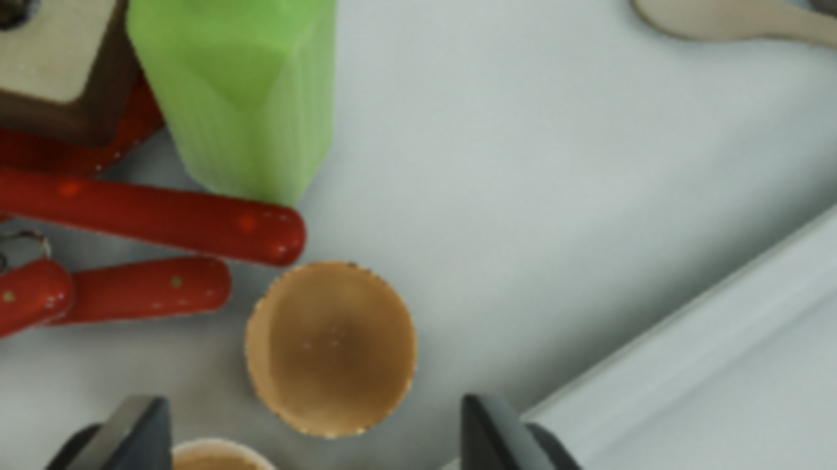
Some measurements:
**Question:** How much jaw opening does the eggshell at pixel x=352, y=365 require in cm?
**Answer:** 4.6cm

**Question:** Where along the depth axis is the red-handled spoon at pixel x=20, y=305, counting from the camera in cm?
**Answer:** 20.1cm

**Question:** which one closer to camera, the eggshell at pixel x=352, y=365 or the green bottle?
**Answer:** the green bottle

